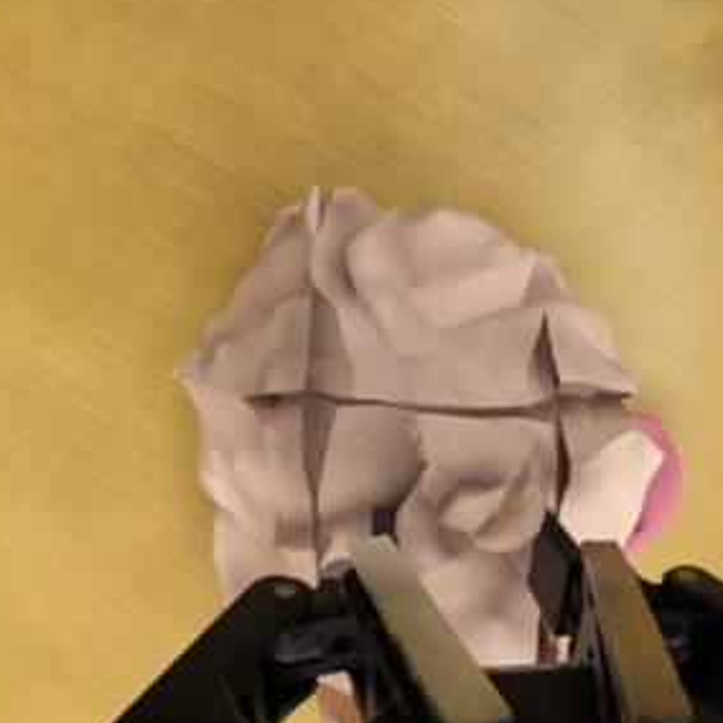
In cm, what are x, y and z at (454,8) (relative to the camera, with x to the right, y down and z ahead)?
(4.2, -17.0, 24.3)

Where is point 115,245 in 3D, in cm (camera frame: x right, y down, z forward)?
(-11.7, -5.9, 26.3)

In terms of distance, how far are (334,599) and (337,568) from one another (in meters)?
0.013

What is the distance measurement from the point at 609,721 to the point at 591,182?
24.7 cm

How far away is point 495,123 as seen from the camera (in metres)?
0.253

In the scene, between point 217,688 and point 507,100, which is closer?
point 217,688

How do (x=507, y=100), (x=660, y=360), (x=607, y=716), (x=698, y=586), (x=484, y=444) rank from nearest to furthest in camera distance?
(x=607, y=716)
(x=698, y=586)
(x=484, y=444)
(x=507, y=100)
(x=660, y=360)

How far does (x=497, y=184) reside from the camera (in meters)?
0.259

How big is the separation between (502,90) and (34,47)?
0.233 meters

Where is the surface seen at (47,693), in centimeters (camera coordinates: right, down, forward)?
(-22.3, 21.9, 31.5)

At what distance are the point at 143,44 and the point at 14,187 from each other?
0.095 meters

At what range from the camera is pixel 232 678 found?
0.282 feet

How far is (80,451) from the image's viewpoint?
0.282 m

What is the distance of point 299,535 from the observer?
17.1cm

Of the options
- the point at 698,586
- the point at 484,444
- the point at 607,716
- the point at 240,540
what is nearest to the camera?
the point at 607,716

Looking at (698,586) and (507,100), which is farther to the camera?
(507,100)

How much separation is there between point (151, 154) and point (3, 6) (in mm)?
136

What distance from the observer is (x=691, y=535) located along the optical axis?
0.957 feet

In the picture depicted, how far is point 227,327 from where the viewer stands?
7.84 inches

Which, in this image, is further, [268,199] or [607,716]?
[268,199]

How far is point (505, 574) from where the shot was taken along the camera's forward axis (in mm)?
153

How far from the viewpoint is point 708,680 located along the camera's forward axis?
0.337ft

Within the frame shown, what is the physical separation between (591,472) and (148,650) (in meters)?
0.286
